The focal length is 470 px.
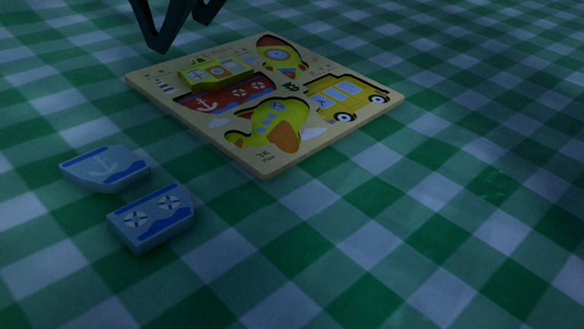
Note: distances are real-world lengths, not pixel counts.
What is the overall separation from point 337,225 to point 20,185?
199 mm

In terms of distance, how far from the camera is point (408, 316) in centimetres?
24.6

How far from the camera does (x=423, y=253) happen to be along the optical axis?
283 millimetres

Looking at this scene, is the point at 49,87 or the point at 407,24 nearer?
the point at 49,87

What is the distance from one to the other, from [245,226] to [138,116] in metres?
0.145

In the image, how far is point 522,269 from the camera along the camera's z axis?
0.279m

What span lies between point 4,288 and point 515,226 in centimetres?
29.9

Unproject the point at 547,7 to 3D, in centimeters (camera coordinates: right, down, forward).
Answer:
(39.6, -24.3, 72.5)

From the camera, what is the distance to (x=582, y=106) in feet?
1.512

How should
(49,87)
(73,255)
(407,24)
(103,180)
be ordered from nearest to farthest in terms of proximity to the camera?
(73,255), (103,180), (49,87), (407,24)

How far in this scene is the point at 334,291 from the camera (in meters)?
0.254

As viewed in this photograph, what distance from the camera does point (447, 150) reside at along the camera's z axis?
0.366 m

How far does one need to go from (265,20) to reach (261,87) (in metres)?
0.166

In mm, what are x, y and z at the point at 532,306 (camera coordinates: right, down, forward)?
(133, 78, 258)

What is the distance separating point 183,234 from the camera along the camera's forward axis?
0.274 m

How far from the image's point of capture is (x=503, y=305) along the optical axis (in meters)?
0.257

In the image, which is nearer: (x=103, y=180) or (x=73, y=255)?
(x=73, y=255)

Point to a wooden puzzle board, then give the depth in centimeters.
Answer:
(327, 101), 40.9 centimeters
